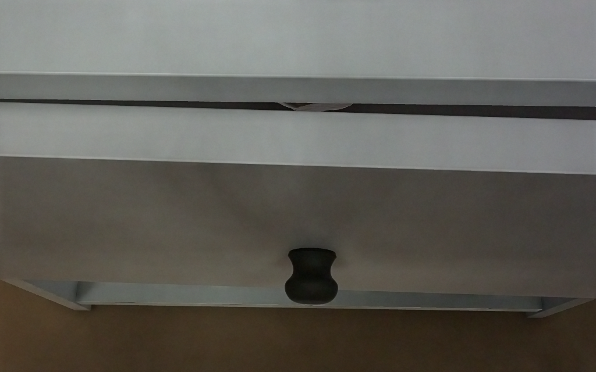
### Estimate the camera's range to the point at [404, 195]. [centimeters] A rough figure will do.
approximately 19 centimeters

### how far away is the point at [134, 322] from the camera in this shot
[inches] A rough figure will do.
approximately 23 inches

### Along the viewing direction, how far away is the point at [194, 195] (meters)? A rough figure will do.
approximately 0.20 meters

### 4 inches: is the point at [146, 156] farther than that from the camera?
yes

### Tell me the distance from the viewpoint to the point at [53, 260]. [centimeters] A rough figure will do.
approximately 30 centimeters

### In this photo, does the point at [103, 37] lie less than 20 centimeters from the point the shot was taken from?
yes

